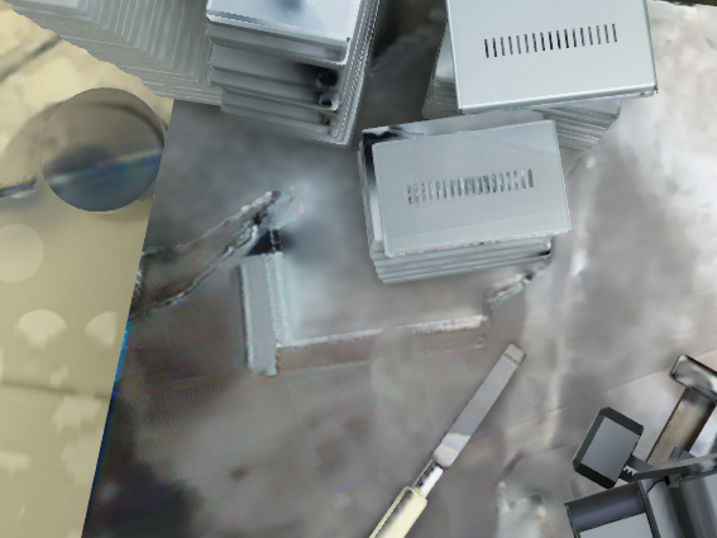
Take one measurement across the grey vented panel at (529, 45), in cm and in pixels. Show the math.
Physical size ~ 17.4 cm
Edge pixels: (451, 55), (649, 31)
Size in the image = sqrt((649 - 451)**2 + (55 - 31)**2) = 199 px
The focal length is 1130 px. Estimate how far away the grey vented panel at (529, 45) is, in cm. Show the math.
Depth = focal length * physical size / size in the image = 1130 * 17.4 / 199 = 98.8 cm
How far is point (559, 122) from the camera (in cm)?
106.4
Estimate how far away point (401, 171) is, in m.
1.032
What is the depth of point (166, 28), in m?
1.010
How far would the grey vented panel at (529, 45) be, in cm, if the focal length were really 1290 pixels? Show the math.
Depth = focal length * physical size / size in the image = 1290 * 17.4 / 199 = 112.8 cm
